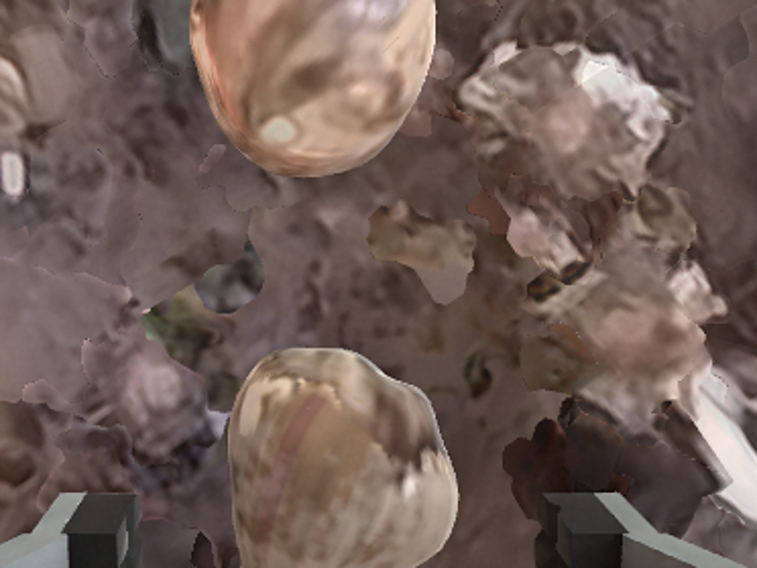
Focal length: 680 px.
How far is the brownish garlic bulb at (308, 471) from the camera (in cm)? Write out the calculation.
Actual size ≈ 4.6 cm
Endpoints: (230, 471), (453, 471)
Size in pixels = 453 − 230 = 223 px
Distance = focal length × actual size ÷ size in pixels = 680 × 4.6 ÷ 223 = 14.0 cm
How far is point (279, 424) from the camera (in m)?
0.13
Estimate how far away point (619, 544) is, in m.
0.11
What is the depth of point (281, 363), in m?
0.14
